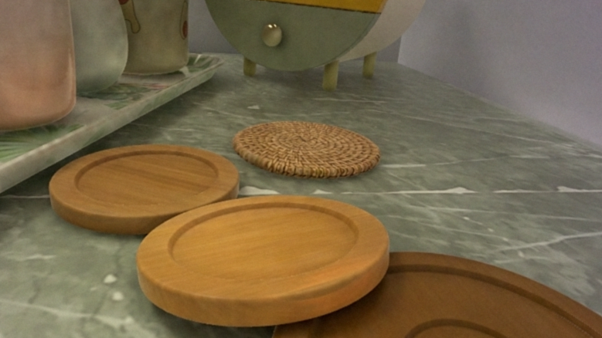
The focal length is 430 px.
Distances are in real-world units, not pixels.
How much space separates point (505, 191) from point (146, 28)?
35.5cm

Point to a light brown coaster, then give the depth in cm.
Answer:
(217, 285), 12.6 cm

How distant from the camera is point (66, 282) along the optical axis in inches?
6.04

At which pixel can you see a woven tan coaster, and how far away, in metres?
(304, 150), 0.280 metres

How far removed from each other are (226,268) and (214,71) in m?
0.377

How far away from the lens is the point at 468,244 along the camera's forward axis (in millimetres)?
201

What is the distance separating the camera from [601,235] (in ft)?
0.718

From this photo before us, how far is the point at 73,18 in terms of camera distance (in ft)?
1.062

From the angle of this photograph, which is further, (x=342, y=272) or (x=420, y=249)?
(x=420, y=249)

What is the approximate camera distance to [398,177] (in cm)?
26.9

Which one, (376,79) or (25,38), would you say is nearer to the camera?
(25,38)

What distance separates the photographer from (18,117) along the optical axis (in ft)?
0.835

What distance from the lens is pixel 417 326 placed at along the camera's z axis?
0.132 meters

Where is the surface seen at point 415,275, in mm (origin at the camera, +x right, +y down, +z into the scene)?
(41, 38, 155)

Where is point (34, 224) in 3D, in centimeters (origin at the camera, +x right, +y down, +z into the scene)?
(-11.5, 2.4, 18.5)

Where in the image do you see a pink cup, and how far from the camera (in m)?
(5, 28), 0.233 m

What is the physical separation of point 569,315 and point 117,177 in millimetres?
200

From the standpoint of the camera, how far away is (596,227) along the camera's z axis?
0.745 ft

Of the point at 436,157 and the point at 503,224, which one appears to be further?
the point at 436,157

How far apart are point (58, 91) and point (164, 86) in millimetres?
150
